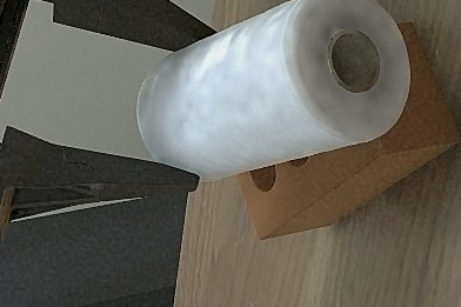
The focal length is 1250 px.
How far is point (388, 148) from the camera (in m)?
0.463
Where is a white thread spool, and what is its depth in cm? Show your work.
Position in the image: (360, 68)
Opposite edges: (254, 16), (291, 159)
Size in the image = √((291 − 254)² + (159 − 16)²) = 148 px
Real size ≈ 4.8 cm
Depth = focal length × real size / size in the image = 1250 × 4.8 / 148 = 40.5 cm
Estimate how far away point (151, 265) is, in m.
1.045
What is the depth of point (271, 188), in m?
0.540
